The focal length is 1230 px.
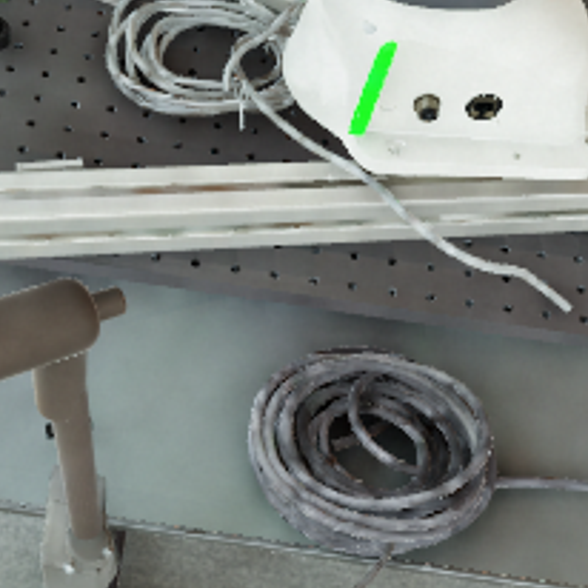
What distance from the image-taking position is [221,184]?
77.4 cm

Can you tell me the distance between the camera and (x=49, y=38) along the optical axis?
0.892 meters

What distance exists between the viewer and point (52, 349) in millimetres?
479

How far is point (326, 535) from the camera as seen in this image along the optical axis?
2.241 feet

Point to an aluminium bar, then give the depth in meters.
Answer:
(84, 204), 0.747 meters

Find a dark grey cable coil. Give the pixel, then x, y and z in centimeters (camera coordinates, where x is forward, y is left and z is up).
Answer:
(429, 398), at (73.1, -8.1, -6.2)

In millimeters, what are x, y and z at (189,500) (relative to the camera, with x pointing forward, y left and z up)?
(697, 59, -116)

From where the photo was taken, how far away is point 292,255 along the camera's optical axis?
797 millimetres

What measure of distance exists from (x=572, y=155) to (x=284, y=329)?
0.215 m

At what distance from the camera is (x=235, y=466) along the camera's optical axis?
28.10 inches

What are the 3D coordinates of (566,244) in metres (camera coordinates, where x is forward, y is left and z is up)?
(0.835, -0.186, 0.034)

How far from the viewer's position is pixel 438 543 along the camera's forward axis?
2.298 ft

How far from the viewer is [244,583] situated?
156.5 centimetres
